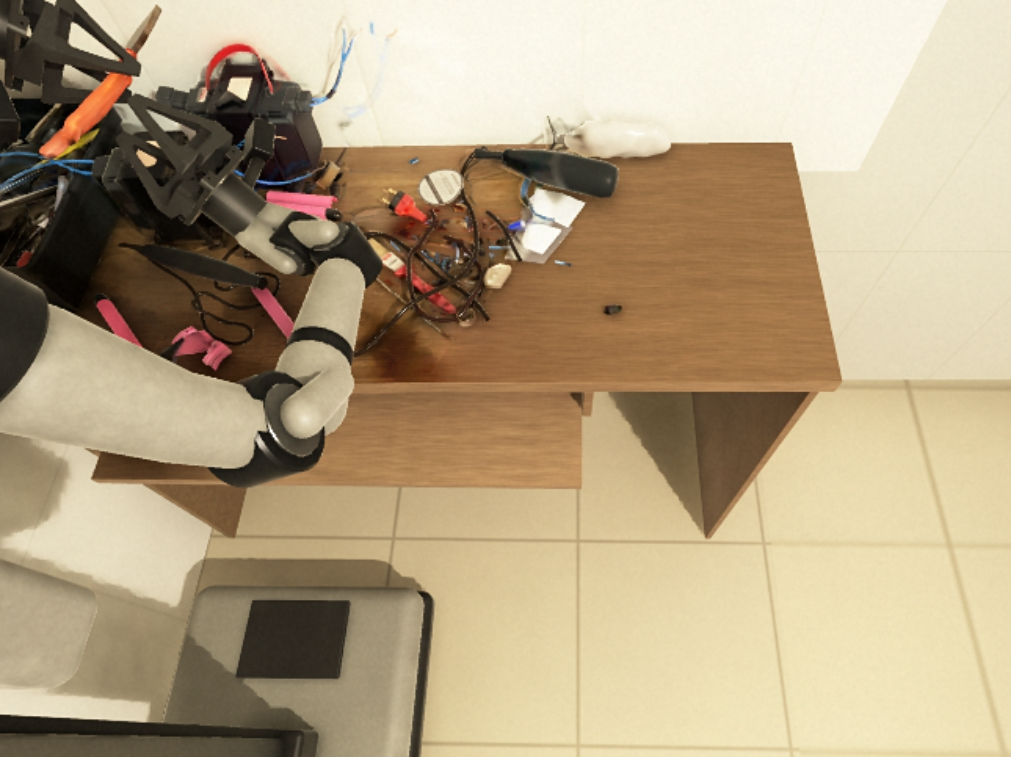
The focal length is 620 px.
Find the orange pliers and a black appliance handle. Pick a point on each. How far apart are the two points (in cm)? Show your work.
Orange pliers: at (108, 90), depth ≈ 62.3 cm
Black appliance handle: at (522, 160), depth ≈ 95.1 cm
Gap in the image plane ≈ 40.7 cm
Depth gap = 95.1 − 62.3 = 32.8 cm
Straight-line distance = √(gap in the image plane² + depth gap²) = √(40.7² + 32.8²) = 52.3 cm
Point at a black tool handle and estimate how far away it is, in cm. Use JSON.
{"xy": [228, 270], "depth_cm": 86.0}
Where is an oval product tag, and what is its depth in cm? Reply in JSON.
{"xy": [450, 185], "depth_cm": 97.1}
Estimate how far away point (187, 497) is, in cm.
131.7
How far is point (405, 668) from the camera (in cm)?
121.0
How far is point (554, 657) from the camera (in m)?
1.39
